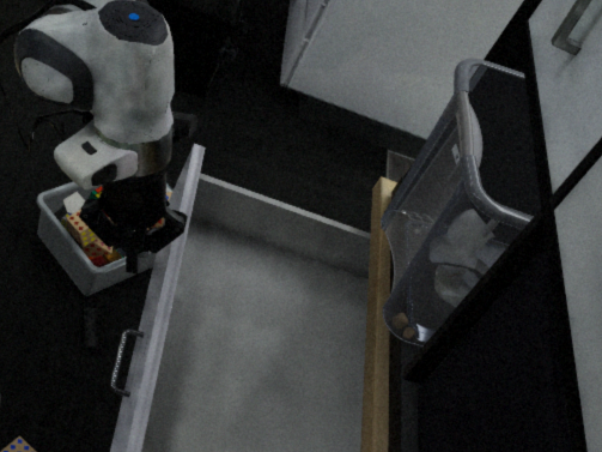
- camera range to the white drawer at [593, 8]: 1.17 meters
- camera range to pixel [320, 278]: 1.68 meters
- pixel [571, 300] depth from viewpoint: 1.01 meters
- camera depth of pixel [36, 214]: 2.43 meters
